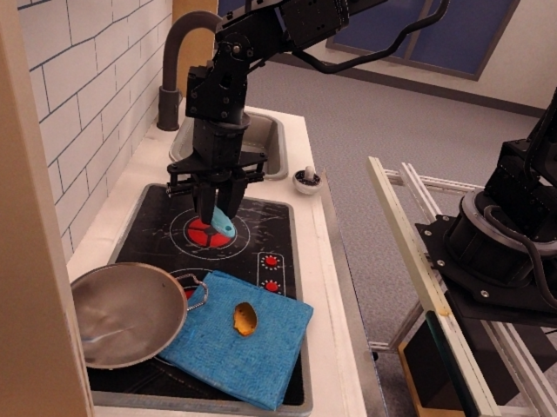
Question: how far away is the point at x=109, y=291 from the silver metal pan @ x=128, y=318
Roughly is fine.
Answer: 3cm.

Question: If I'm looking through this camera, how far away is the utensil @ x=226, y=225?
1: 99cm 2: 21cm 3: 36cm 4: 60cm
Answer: 3

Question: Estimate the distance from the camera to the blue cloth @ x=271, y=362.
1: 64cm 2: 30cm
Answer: 2

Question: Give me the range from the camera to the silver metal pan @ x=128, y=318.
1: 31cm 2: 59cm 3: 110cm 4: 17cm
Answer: 1

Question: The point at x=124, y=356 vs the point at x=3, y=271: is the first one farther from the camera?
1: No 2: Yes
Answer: 2

